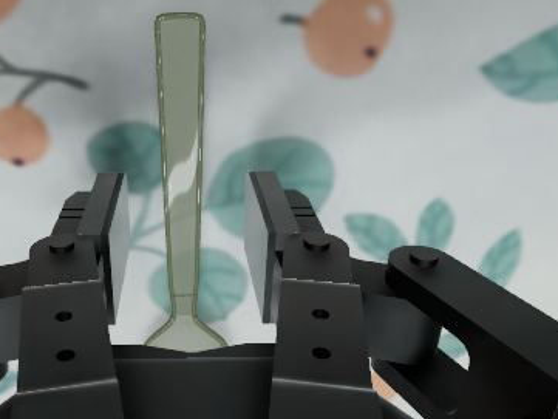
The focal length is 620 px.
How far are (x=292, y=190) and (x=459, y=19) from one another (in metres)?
0.06

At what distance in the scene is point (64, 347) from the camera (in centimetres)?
7.8

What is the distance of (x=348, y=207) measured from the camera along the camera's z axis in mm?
184

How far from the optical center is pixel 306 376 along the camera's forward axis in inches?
3.03

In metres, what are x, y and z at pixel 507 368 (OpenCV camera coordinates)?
(0.033, 0.023, 0.096)

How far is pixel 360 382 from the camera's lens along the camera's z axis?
77 millimetres

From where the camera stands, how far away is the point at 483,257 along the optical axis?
0.655 feet

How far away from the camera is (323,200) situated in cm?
18.1

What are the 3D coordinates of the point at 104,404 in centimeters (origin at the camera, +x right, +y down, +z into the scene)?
(-1.9, 2.2, 6.6)

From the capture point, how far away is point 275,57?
0.519ft

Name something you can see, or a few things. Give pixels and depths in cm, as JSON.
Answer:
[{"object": "spoon", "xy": [190, 333], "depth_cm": 19.7}]

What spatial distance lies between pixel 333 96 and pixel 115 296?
7.7 cm

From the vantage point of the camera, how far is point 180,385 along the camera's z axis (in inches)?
3.23
